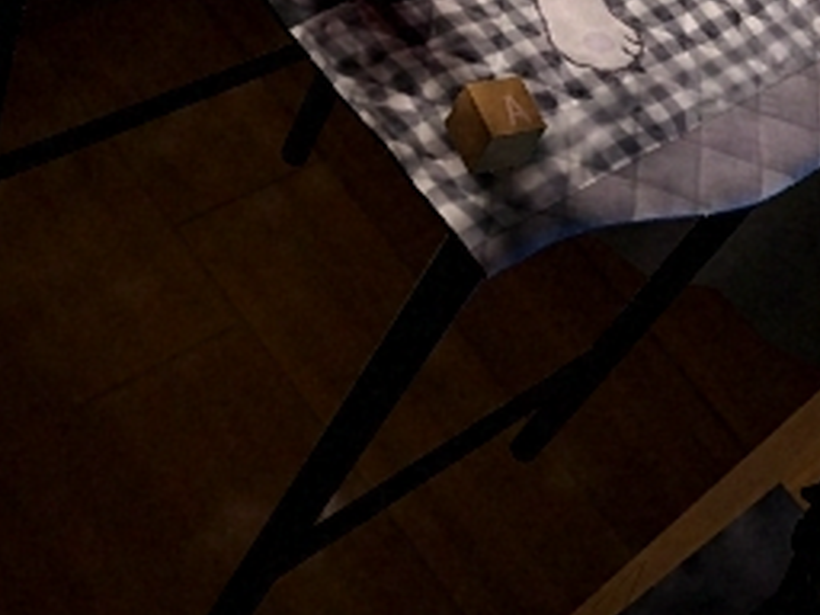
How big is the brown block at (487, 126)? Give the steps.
Real size ≈ 4.1 cm
Edges: (455, 143), (534, 103)
Apparent size = √((534 − 455)² + (143 − 103)²) = 89 px
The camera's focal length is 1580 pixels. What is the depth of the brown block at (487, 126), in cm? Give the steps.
Depth = focal length × real size / apparent size = 1580 × 4.1 / 89 = 72.8 cm
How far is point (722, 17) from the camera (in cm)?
85.4
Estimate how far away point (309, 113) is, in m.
1.576
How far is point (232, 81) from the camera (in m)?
1.396
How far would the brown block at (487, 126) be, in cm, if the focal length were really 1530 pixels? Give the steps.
Depth = focal length × real size / apparent size = 1530 × 4.1 / 89 = 70.5 cm
